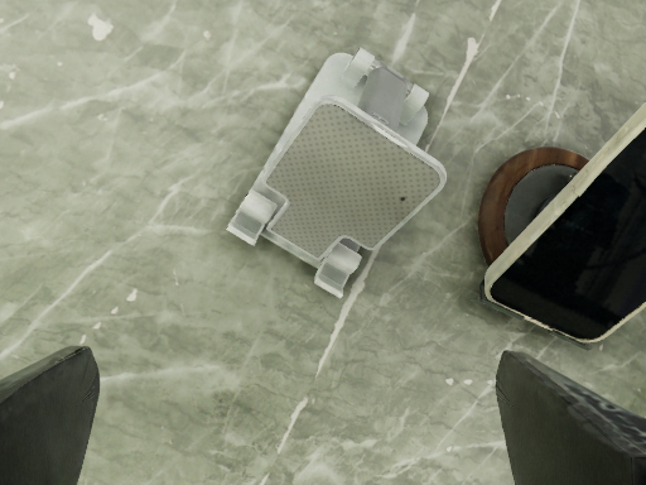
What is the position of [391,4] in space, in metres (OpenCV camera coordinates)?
(0.039, -0.136, 0.400)

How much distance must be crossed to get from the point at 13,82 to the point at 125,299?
0.119 metres

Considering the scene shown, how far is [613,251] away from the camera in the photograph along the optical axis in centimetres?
34.0

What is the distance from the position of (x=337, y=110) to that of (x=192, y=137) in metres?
0.108

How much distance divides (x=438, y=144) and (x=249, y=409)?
0.179 metres

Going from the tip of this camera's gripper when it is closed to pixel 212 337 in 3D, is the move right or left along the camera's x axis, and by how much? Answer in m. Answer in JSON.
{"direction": "left", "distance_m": 0.050}

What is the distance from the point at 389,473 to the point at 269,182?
0.544ft

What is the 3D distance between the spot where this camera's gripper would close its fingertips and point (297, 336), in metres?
0.221

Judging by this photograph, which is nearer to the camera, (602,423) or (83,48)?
(602,423)

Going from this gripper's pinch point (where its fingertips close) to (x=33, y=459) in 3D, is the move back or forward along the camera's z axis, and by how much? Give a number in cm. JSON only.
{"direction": "back", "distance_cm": 2.7}

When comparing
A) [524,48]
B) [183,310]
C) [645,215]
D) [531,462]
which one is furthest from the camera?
[524,48]

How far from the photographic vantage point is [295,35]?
0.382 m

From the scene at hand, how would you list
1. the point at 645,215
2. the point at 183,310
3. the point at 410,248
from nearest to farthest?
1. the point at 645,215
2. the point at 183,310
3. the point at 410,248

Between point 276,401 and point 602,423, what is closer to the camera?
point 602,423

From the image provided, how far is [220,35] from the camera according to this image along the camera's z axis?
0.371 metres

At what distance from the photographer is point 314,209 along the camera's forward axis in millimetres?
329

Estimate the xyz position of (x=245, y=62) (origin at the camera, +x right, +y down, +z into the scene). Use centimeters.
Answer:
(-4.1, -9.6, 37.3)

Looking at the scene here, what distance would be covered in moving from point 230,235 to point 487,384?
164 mm

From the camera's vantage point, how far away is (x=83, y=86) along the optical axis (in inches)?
13.77

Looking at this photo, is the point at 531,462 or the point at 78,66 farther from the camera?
the point at 78,66

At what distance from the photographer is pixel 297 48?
0.382 metres

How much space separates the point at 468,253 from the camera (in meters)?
0.395

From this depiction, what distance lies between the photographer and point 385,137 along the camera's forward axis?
285mm

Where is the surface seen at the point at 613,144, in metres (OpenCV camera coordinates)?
(0.126, -0.042, 0.304)

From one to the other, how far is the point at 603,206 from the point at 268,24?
0.196 m

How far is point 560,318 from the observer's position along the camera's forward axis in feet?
1.239

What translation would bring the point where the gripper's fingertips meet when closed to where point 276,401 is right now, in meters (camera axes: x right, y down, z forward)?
(-0.018, 0.060, 0.212)
